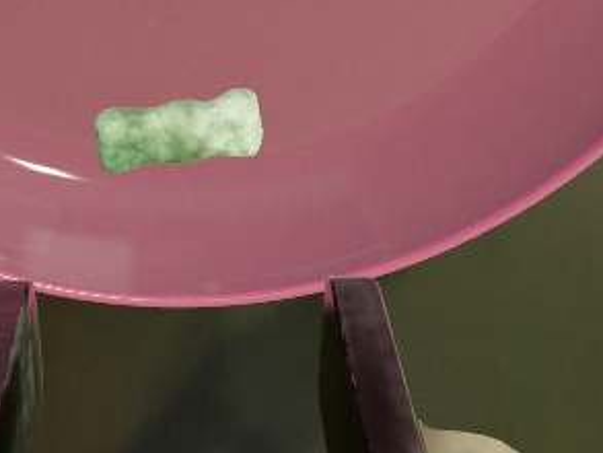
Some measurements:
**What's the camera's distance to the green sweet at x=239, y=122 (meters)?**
0.180 m

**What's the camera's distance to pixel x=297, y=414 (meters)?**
0.234 m

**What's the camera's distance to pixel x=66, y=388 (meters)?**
0.223 m

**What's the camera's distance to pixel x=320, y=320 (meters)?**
0.220 m

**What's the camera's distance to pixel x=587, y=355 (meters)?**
0.232 m

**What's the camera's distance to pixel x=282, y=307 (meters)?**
0.217 m

